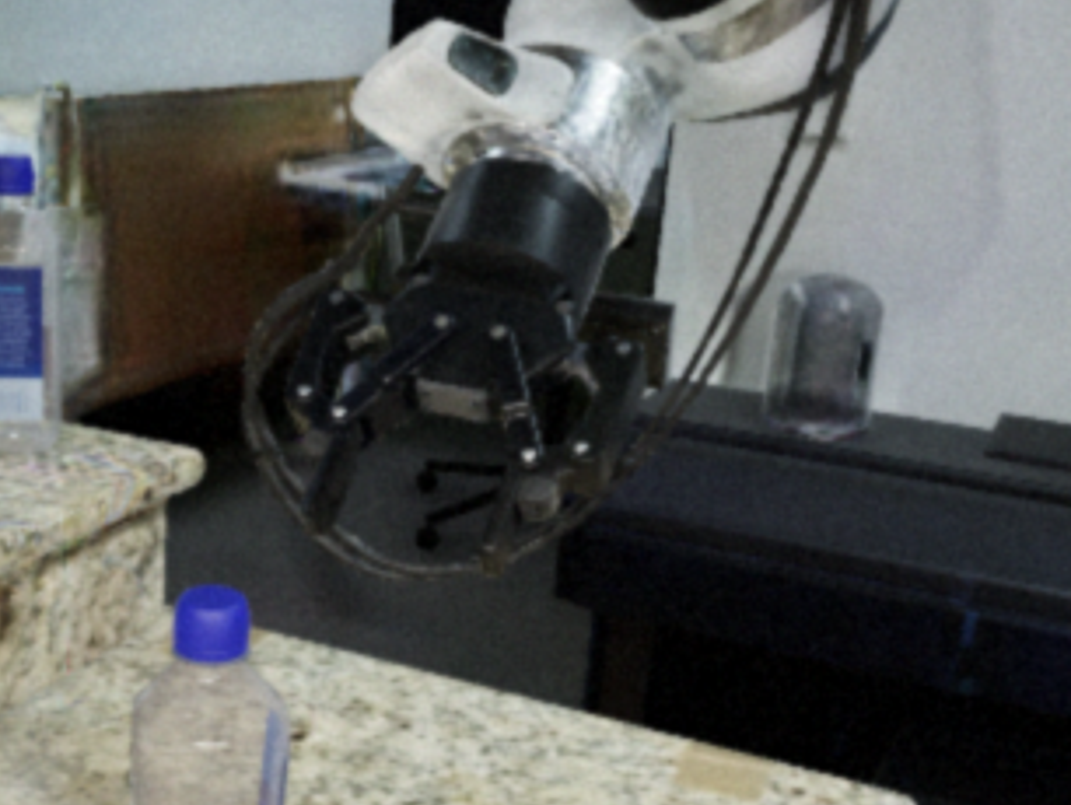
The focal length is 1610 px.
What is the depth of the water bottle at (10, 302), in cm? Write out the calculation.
Real span ≈ 15.5 cm
Edge pixels: (10, 196), (10, 450)
Span in the image = 450 - 196 = 254 px
Distance = focal length × real span / span in the image = 1610 × 15.5 / 254 = 98.2 cm
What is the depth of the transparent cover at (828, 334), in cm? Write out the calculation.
Real span ≈ 17.6 cm
Edge pixels: (814, 430), (838, 273)
Span in the image = √((838 - 814)² + (430 - 273)²) = 159 px
Distance = focal length × real span / span in the image = 1610 × 17.6 / 159 = 178.2 cm
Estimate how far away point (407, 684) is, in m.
1.000
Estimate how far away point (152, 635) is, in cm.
105.1
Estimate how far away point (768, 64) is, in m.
0.656
